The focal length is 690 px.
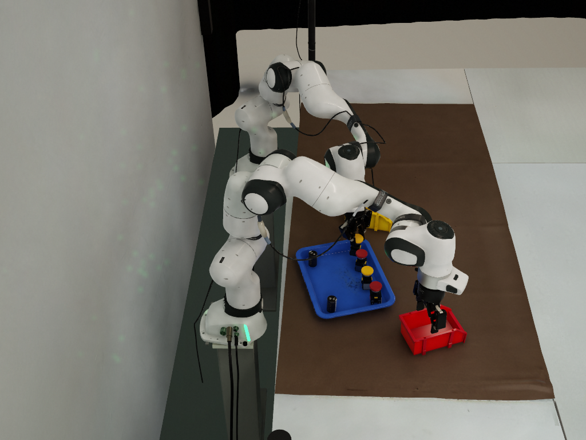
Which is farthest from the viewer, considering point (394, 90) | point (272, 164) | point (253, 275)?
point (394, 90)

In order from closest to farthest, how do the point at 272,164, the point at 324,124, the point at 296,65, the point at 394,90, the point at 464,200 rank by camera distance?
1. the point at 272,164
2. the point at 296,65
3. the point at 464,200
4. the point at 324,124
5. the point at 394,90

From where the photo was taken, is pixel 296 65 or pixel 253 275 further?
pixel 296 65

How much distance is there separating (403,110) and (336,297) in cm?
120.1

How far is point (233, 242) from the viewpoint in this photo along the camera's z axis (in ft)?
6.815

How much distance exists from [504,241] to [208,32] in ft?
6.684

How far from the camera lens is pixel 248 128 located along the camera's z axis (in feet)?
8.819

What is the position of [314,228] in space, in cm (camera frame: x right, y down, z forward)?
(7.9, 3.0, 254.7)

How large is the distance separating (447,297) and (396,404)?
456 millimetres

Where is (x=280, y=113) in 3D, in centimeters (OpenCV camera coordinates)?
(-4.9, -42.5, 276.4)

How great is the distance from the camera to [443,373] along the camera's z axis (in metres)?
2.043

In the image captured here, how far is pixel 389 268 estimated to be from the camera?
7.811 ft

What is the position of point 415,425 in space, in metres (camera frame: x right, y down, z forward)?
(0.337, 0.568, 1.916)

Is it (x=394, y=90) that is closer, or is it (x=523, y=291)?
(x=523, y=291)

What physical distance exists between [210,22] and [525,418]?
261.5cm

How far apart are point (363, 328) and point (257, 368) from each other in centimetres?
52.6

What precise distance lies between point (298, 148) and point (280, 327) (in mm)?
982

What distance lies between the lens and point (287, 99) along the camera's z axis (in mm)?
2762

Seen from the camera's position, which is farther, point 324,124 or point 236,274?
point 324,124

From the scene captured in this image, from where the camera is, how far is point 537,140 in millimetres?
2944

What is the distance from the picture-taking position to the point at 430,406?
1.962 m

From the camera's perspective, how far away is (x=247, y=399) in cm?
249.7

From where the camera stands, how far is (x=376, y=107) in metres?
3.170
